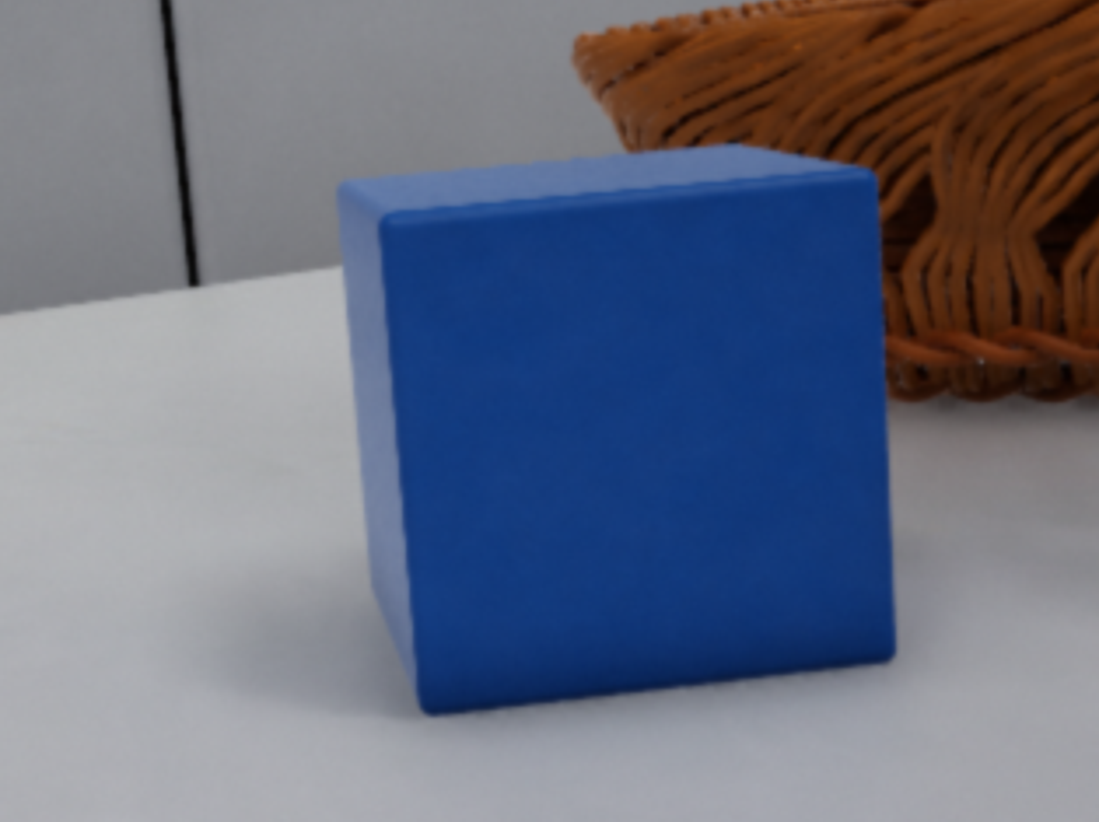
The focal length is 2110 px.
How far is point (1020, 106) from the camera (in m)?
0.303
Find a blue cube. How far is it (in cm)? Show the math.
Pixel: (565, 477)
Edges: (603, 157), (652, 692)
Apparent span = √((652 - 603)² + (692 - 157)²) = 537 px
True span ≈ 5.7 cm
Depth = focal length × true span / apparent span = 2110 × 5.7 / 537 = 22.4 cm
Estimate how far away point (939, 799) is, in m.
0.177
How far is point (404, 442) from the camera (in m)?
0.202
